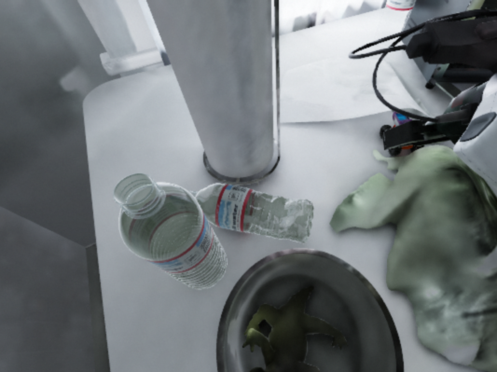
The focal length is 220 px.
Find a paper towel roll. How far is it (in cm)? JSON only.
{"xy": [198, 43], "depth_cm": 20.1}
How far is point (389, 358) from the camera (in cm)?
19.0
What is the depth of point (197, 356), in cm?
25.2
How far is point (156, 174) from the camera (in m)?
0.40
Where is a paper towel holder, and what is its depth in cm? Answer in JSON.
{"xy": [278, 56], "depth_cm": 25.4}
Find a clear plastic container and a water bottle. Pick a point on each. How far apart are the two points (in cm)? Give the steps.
Clear plastic container: pixel (281, 225), depth ≈ 29.9 cm
Water bottle: pixel (171, 213), depth ≈ 16.0 cm
Gap in the image plane ≈ 9.3 cm
Depth gap = 29.9 - 16.0 = 13.9 cm
Straight-line distance = √(gap in the image plane² + depth gap²) = √(9.3² + 13.9²) = 16.7 cm
